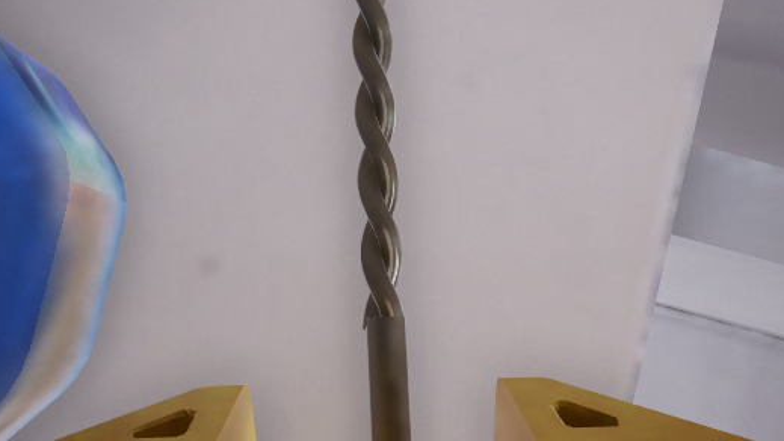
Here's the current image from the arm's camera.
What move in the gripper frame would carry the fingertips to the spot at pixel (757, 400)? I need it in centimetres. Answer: 14.4 to the right; 14.5 down; 14.9 forward
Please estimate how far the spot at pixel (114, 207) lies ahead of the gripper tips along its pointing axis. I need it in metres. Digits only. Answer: 0.020
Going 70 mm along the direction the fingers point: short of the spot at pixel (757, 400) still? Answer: yes
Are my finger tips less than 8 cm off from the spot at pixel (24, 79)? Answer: yes
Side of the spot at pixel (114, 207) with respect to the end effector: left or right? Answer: left
